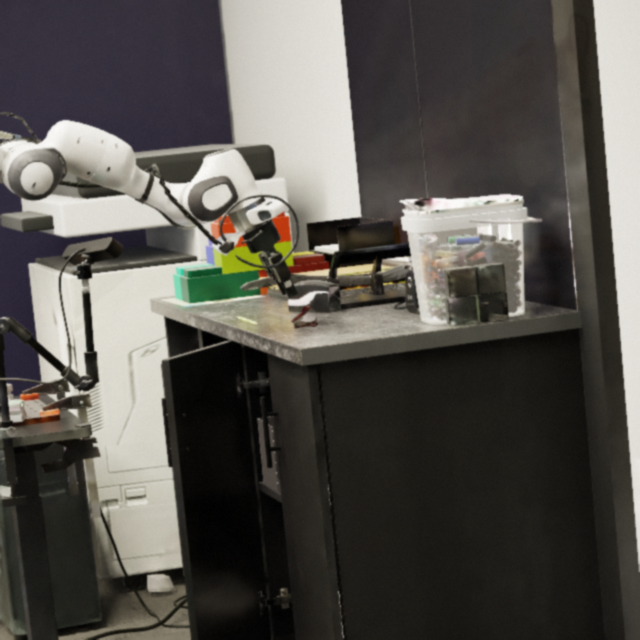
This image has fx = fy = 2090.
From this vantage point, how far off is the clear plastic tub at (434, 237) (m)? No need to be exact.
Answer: 4.4 m
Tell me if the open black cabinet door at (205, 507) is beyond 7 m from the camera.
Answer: no
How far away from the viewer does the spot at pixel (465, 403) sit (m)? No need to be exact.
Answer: 4.4 m
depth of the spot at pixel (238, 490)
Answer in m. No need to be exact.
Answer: 4.8 m
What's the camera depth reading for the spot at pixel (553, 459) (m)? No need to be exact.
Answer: 4.4 m
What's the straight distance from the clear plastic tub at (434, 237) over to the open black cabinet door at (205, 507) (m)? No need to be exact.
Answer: 0.8 m
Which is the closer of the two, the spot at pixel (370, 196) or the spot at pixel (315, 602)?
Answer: the spot at pixel (315, 602)
